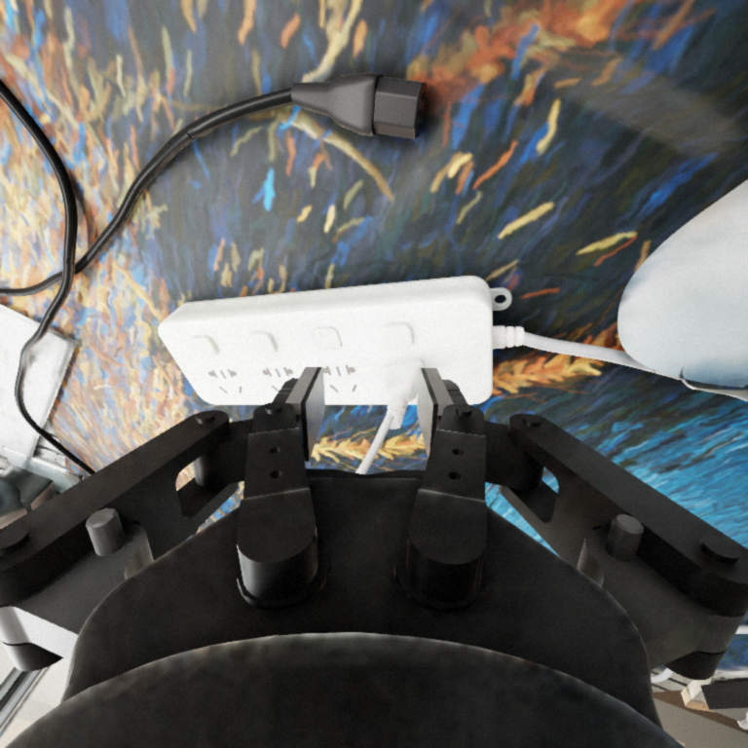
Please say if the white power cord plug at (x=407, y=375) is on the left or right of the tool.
Right for the white power cord plug at (x=407, y=375).
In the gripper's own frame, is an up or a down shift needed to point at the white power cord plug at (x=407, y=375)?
To aim directly at the white power cord plug at (x=407, y=375), the end effector must shift, in its own frame, down.
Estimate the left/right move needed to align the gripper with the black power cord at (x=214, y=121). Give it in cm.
About 7.0 centimeters left.
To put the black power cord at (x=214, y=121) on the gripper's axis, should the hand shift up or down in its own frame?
To aim directly at the black power cord at (x=214, y=121), the end effector must shift, in its own frame, up.
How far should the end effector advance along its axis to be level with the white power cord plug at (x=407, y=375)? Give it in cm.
4.9 centimeters more.
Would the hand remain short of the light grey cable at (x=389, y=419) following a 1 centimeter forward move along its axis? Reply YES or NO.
YES.
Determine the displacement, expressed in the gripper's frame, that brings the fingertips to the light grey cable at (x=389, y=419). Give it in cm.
The TCP reaches the light grey cable at (x=389, y=419) after a tool-frame translation of 0.9 centimeters right, 2.3 centimeters down and 2.0 centimeters forward.
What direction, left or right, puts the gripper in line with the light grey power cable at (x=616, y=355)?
Looks like right.
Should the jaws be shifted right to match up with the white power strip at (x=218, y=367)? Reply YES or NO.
NO.
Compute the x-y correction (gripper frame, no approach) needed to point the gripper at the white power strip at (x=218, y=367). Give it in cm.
The gripper should go 10.3 centimeters left and 2.4 centimeters down.
